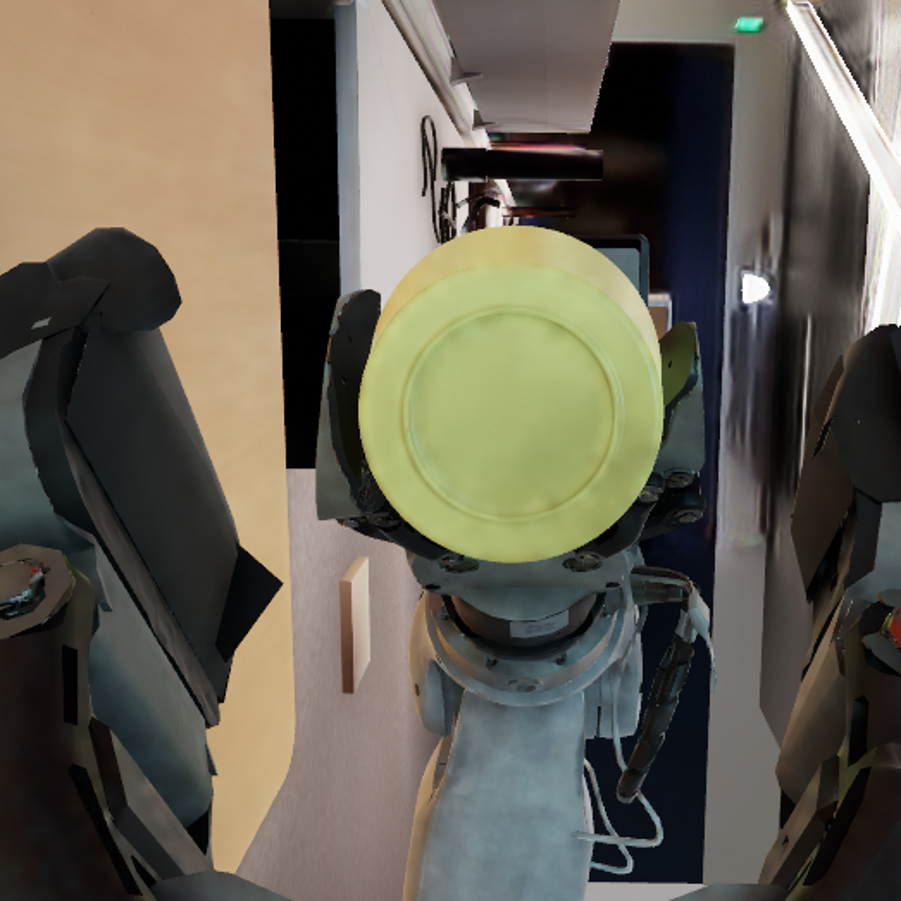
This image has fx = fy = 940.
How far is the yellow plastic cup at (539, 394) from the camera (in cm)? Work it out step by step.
True span: about 5.2 cm
Opposite edges: (360, 394), (662, 394)
Span in pixels = 662 - 360 = 302 px
Depth = focal length * true span / span in pixels = 940 * 5.2 / 302 = 16.2 cm
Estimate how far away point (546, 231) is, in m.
0.230
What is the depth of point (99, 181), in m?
0.556
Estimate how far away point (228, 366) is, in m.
0.784
